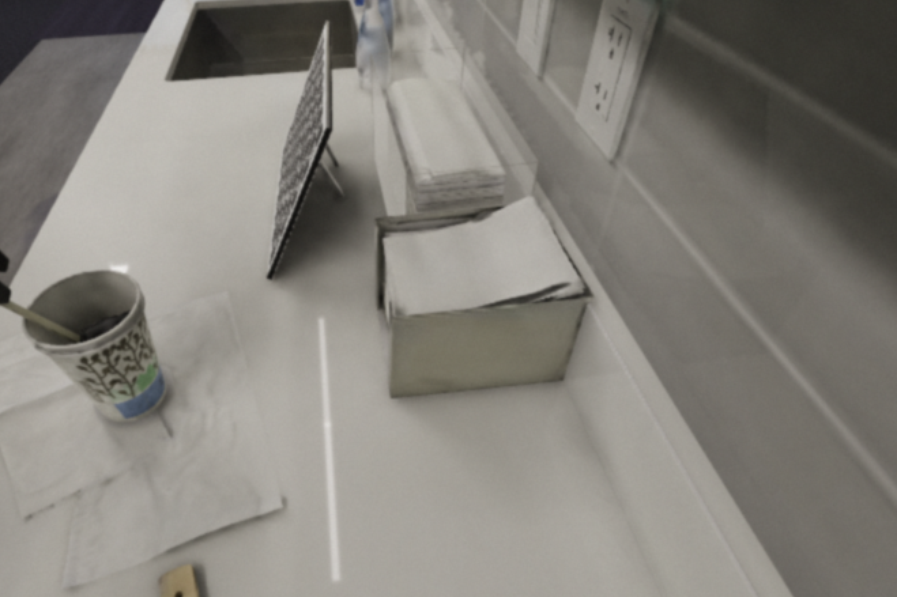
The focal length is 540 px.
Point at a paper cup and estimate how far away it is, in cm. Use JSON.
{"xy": [128, 358], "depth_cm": 44.6}
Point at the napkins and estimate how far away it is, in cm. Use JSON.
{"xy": [513, 267], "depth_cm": 48.8}
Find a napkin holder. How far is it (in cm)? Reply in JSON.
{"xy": [479, 355], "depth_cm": 48.5}
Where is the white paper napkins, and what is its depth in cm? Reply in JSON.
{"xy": [44, 407], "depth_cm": 50.9}
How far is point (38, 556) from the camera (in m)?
0.42
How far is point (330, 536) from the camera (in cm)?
42.3
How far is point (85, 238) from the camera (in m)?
0.70
